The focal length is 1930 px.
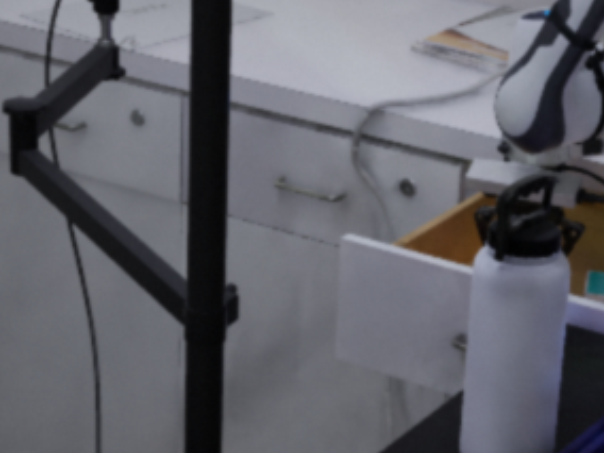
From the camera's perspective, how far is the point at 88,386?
300.4 centimetres

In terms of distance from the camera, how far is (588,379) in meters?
1.990

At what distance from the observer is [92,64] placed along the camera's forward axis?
1.901m

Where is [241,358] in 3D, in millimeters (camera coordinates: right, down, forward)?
(-88, 192, 2812)

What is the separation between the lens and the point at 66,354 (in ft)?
9.870

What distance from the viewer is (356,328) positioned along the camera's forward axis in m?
2.293

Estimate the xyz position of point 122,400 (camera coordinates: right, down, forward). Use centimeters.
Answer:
(-27.6, 26.8, 297.3)

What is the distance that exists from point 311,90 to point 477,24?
359 millimetres

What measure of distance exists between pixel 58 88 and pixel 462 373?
25.56 inches

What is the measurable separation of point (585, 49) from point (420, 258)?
12.49 inches

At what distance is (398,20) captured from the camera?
296.3 cm

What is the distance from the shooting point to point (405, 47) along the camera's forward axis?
2.826m

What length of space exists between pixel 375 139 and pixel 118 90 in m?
0.419

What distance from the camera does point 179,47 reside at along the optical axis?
9.118 feet
